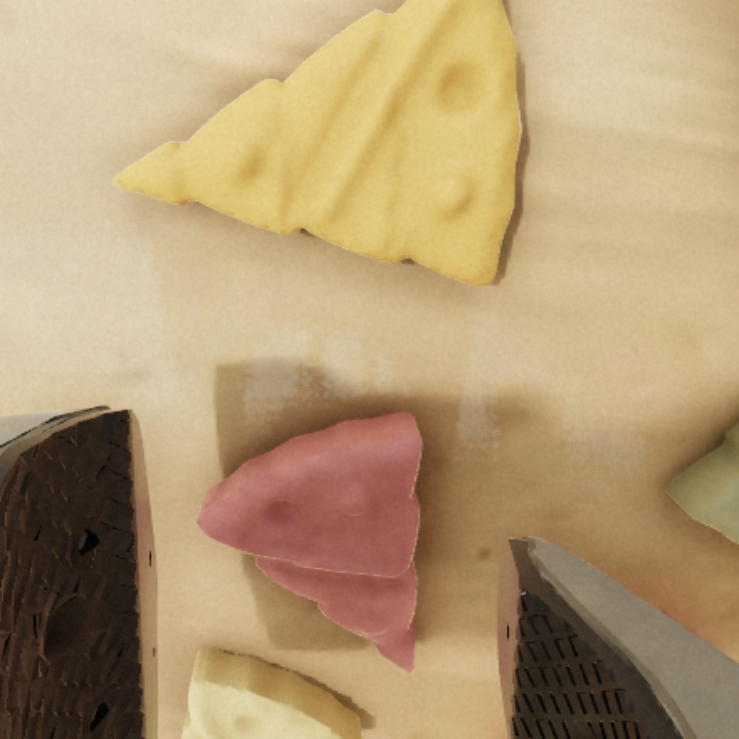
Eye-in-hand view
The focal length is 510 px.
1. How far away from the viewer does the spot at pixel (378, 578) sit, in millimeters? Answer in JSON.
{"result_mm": 88}
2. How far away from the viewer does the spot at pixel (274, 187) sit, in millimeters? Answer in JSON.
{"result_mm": 60}
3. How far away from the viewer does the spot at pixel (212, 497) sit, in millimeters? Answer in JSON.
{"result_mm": 83}
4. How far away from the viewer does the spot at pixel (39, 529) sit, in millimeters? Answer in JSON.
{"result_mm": 40}
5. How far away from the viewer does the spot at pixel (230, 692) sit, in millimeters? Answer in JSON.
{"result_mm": 97}
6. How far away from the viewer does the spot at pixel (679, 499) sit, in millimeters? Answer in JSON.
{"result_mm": 91}
